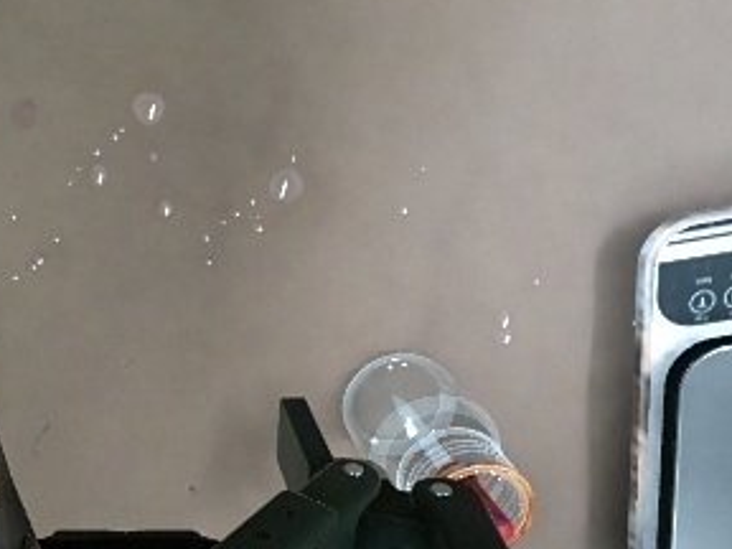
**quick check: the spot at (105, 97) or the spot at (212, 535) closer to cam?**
The spot at (105, 97)

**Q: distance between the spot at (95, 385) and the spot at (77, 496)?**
Around 66 millimetres

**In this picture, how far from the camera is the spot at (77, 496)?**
Around 362 millimetres

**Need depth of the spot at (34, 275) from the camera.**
Around 327 millimetres

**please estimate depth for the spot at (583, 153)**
Around 385 millimetres

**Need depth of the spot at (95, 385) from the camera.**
Around 349 millimetres

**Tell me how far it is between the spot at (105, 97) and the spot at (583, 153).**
Around 215 millimetres

